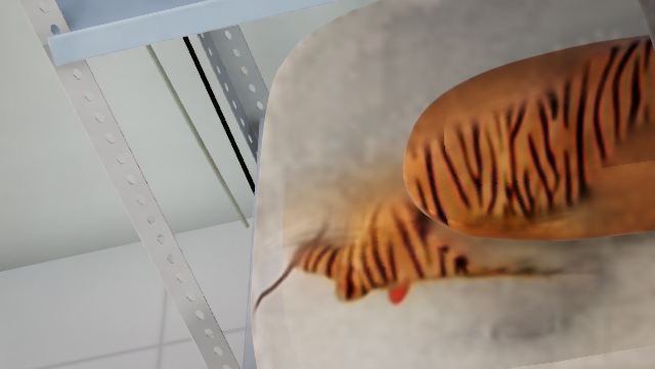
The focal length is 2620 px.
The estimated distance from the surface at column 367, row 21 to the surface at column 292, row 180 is 20 centimeters.
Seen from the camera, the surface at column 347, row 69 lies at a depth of 246 centimeters.
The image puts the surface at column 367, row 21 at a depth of 250 centimeters.
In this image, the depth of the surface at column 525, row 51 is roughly 239 centimeters.
